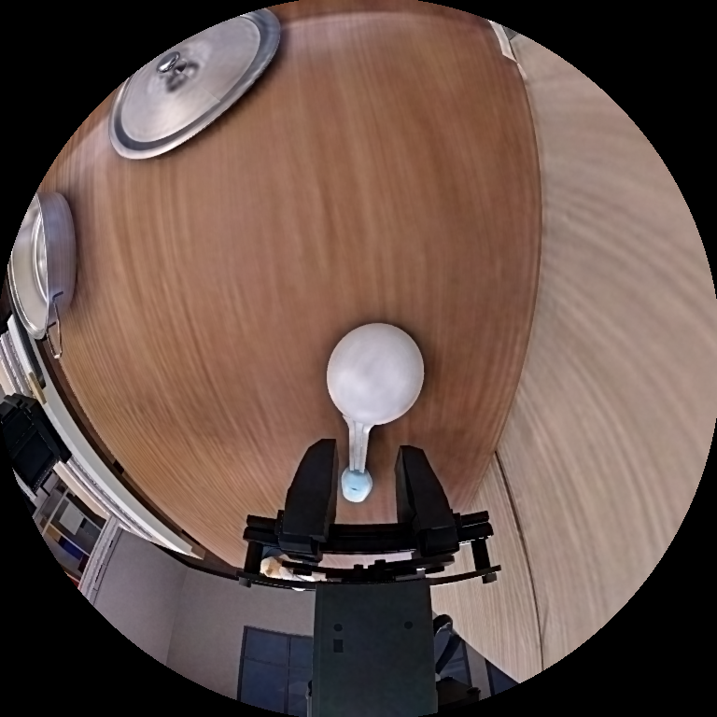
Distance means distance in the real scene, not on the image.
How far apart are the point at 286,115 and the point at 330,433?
152mm

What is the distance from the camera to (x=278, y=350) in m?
0.108

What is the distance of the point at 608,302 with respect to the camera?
2.16 inches

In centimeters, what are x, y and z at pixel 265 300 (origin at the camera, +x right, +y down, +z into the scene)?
(-3.8, -2.4, 9.7)

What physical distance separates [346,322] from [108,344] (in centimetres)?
15.2

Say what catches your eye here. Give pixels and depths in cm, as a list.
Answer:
- silver pot lid [179, 139]: 5.5 cm

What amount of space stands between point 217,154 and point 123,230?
6.3 cm

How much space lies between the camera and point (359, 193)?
7.8 centimetres

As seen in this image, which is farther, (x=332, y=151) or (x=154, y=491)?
(x=154, y=491)

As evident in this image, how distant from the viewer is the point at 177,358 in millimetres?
108

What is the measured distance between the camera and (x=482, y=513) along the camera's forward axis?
81 millimetres

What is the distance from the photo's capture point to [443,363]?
113 millimetres

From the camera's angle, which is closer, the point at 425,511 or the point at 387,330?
the point at 425,511

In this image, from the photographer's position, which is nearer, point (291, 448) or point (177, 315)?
point (177, 315)

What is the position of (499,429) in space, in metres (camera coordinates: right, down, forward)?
(0.090, 0.046, 0.138)

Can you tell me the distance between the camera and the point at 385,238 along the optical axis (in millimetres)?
87

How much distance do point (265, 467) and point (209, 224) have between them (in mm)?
144

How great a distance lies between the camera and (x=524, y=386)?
0.117 metres
